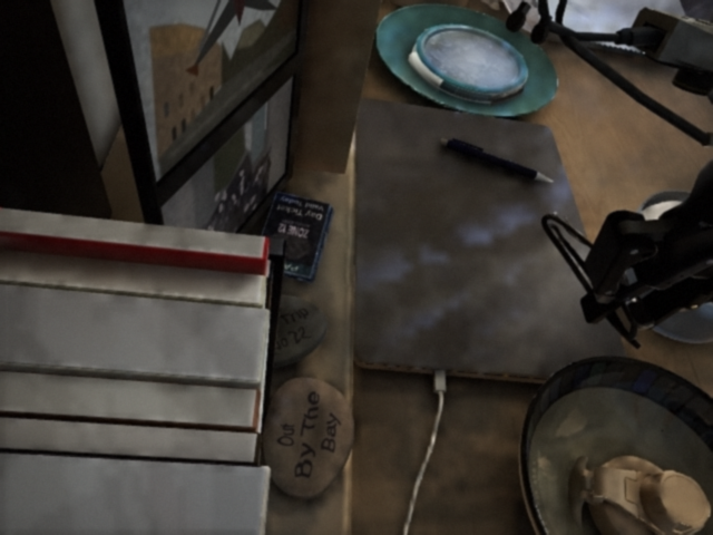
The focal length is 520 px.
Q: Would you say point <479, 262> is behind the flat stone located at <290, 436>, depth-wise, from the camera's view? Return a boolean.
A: true
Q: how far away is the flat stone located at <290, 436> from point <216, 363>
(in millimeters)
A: Point <216, 363> and the flat stone located at <290, 436> sit about 215 mm from each other.
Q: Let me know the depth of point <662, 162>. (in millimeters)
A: Seen from the camera, point <662, 162> lies at a depth of 703 mm.
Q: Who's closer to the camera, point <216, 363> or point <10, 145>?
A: Checking point <216, 363> against point <10, 145>, the one with less depth is point <216, 363>.
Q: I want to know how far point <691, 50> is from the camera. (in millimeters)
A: The photo places point <691, 50> at a depth of 280 mm.
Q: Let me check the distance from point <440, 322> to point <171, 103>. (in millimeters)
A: In the real scene, point <440, 322> and point <171, 103> are separated by 285 mm, point to point.
